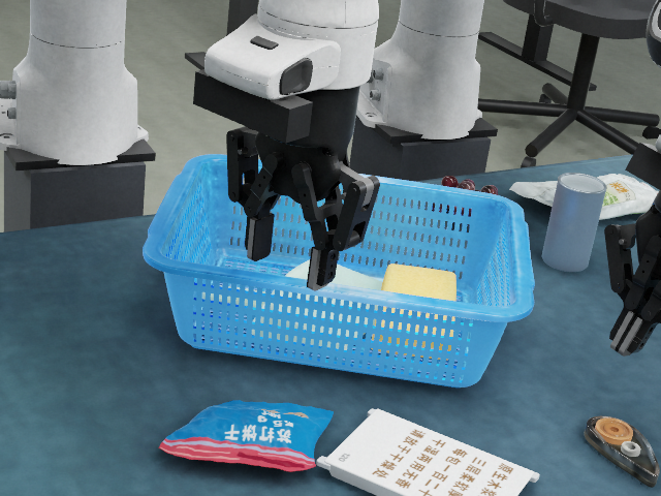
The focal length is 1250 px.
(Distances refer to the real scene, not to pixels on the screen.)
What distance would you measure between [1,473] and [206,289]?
0.241m

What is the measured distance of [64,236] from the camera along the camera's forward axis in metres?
1.325

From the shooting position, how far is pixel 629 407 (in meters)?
1.153

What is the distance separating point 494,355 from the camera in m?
1.207

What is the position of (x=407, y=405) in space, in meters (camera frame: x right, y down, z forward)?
(0.068, 0.140, 1.112)

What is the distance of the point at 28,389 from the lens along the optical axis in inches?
41.96

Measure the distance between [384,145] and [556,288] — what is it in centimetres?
45.0

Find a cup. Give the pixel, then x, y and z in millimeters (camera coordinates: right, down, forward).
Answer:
(586, 190), at (285, -64, 1395)

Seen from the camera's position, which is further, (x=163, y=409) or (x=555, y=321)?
(x=555, y=321)

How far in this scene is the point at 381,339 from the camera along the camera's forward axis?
45.77 inches

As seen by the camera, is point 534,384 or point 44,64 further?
point 44,64

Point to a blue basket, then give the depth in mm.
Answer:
(206, 234), 1288 mm

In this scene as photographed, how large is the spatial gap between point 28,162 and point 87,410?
1.643 feet

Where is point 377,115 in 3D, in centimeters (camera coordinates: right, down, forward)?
(6.5, -18.4, 173.1)

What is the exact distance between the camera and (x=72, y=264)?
1272 mm

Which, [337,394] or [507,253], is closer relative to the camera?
[337,394]

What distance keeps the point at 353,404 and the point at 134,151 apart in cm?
55.9

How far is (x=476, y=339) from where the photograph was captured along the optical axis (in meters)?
1.096

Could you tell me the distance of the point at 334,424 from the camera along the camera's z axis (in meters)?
1.073
